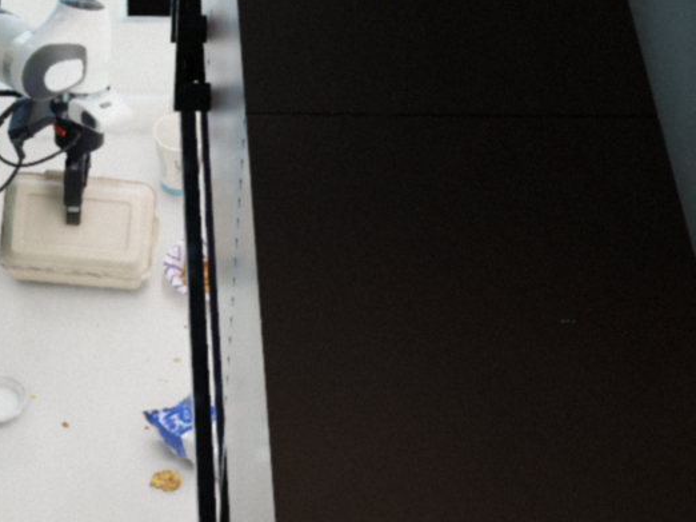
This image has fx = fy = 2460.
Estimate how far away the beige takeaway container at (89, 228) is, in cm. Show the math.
Actual size ≈ 25.4 cm
Edge pixels: (1, 221), (159, 235)
Apparent size = √((159 − 1)² + (235 − 221)²) = 159 px
Distance = focal length × actual size ÷ apparent size = 2460 × 25.4 ÷ 159 = 393.0 cm
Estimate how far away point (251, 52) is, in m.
2.042
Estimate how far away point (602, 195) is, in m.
1.936
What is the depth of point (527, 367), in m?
1.794
